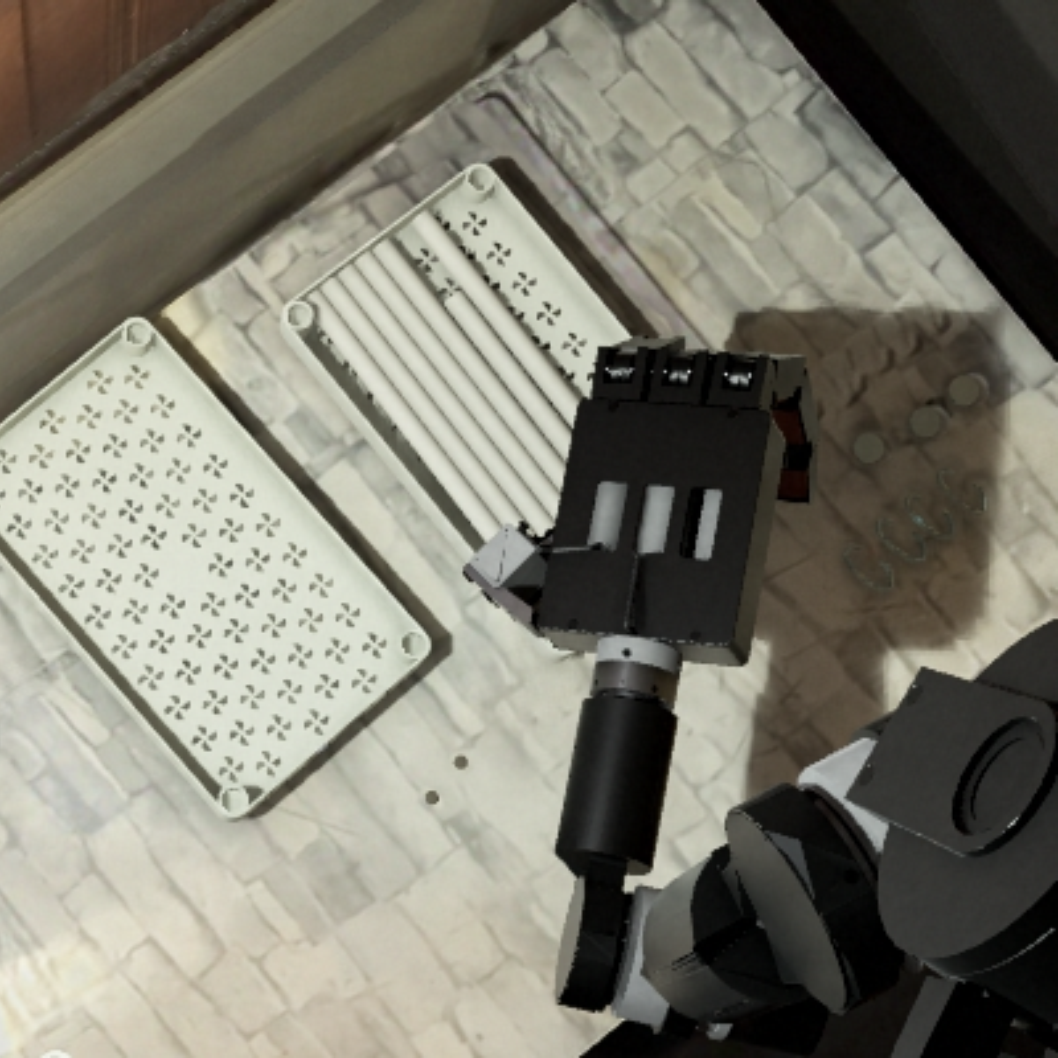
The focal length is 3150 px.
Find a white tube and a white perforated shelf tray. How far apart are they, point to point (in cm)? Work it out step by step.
White tube: pixel (331, 321), depth ≈ 184.8 cm
White perforated shelf tray: pixel (273, 501), depth ≈ 183.8 cm
Offset in the image plane ≈ 11.1 cm
Depth offset = 184.8 − 183.8 = 1.0 cm
Straight-line distance = √(offset in the image plane² + depth offset²) = √(11.1² + 1.0²) = 11.1 cm
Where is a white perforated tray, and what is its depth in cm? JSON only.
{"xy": [607, 331], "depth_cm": 186.7}
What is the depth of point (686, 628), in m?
1.631
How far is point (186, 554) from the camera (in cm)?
183.0
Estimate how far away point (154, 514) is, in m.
1.834
